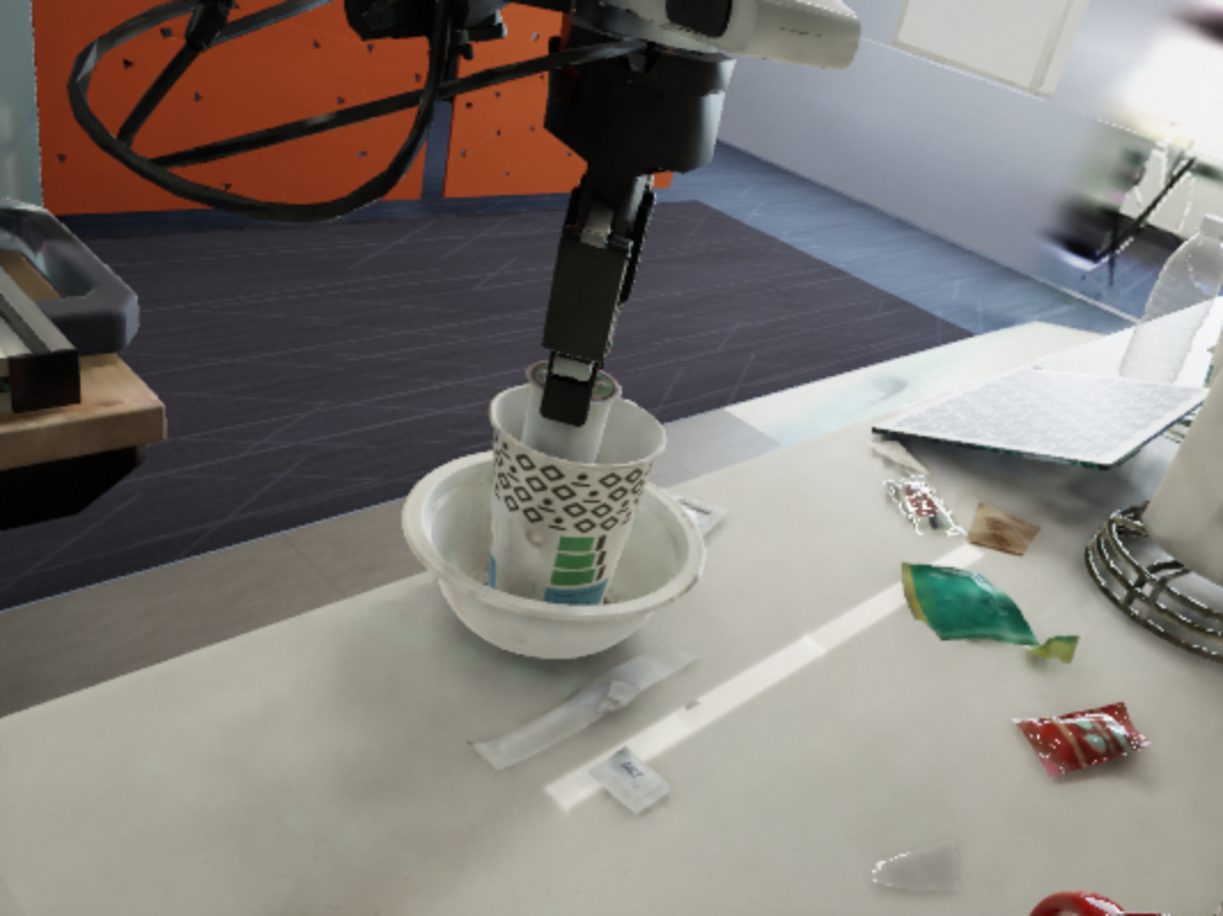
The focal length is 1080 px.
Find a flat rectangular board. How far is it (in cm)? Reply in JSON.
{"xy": [1077, 428], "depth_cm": 88.6}
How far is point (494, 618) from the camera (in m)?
0.523
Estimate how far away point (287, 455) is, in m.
2.230
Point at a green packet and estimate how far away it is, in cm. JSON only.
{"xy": [967, 593], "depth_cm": 68.9}
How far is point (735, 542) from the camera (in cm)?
70.3
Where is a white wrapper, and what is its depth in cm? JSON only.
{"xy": [579, 703], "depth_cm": 53.1}
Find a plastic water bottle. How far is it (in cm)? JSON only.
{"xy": [1194, 297], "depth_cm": 110.9}
